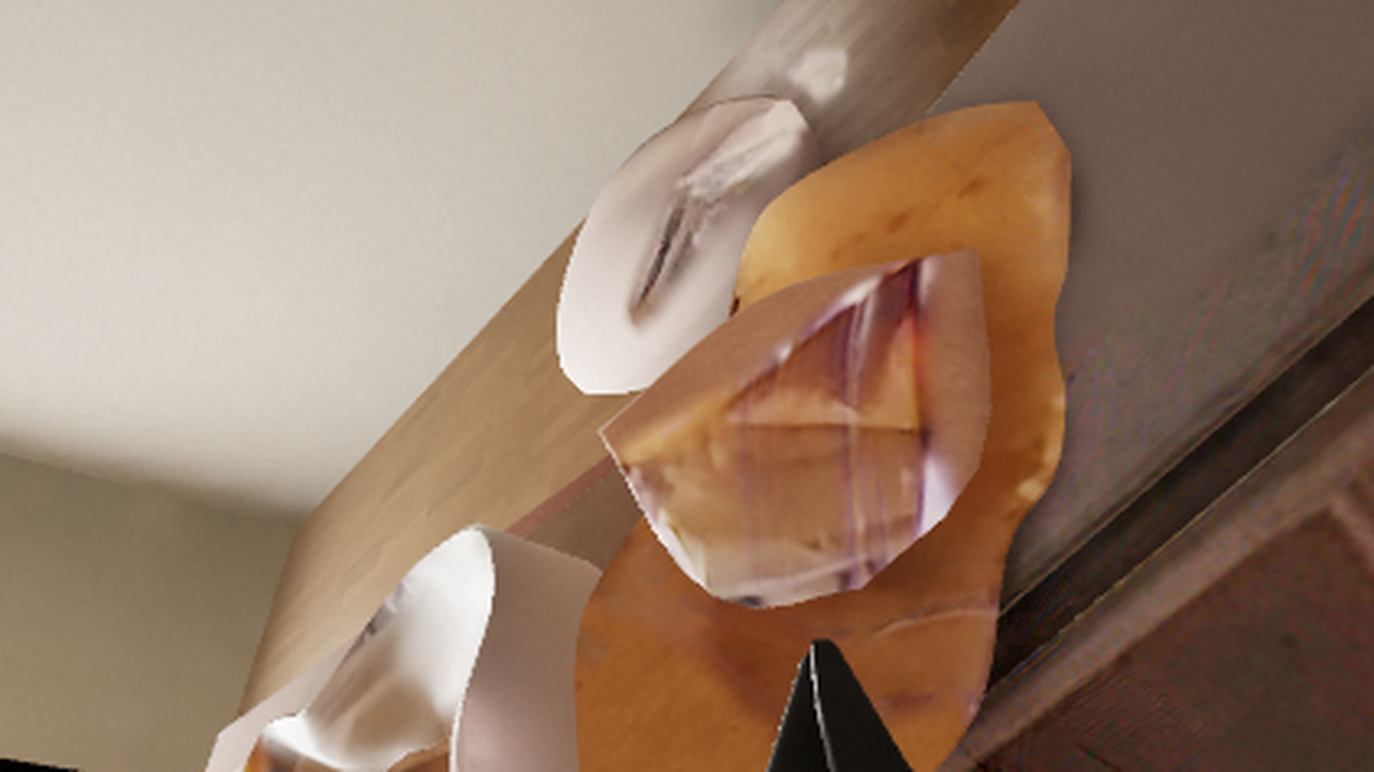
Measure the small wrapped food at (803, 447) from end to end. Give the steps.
Physical size: about 14.6 cm
Endpoints: (661, 542), (986, 325)
Size in the image = sqrt((986 - 661)^2 + (542 - 325)^2) = 391 px
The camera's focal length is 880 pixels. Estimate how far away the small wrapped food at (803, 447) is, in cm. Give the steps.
Depth = focal length * physical size / size in the image = 880 * 14.6 / 391 = 32.9 cm
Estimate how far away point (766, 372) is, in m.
0.362
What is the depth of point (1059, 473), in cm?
29.6
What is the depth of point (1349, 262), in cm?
25.0
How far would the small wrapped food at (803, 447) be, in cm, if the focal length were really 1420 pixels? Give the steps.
Depth = focal length * physical size / size in the image = 1420 * 14.6 / 391 = 53.0 cm
